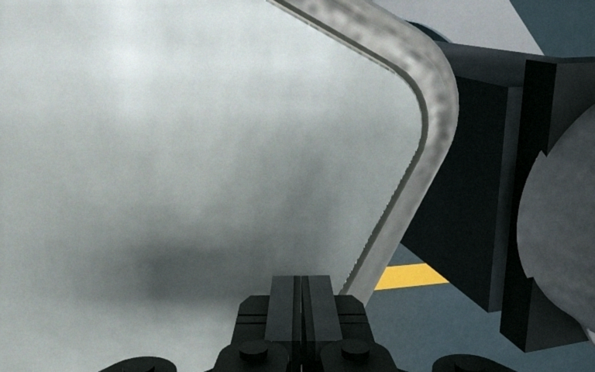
The fingertips would draw level with the point at (46, 284) after a forward move of 1.1 cm.
Centering the tool tip on the point at (82, 218) calls for a sideways translation of 5.3 cm left.
Before approaching the point at (519, 334), the arm must first move 13.4 cm right and 10.8 cm down.
The arm's lateral step to align the jaws with the point at (46, 284) is 6.2 cm left.
The remaining forward travel before the fingers are even with the point at (519, 334) is 21.6 cm.
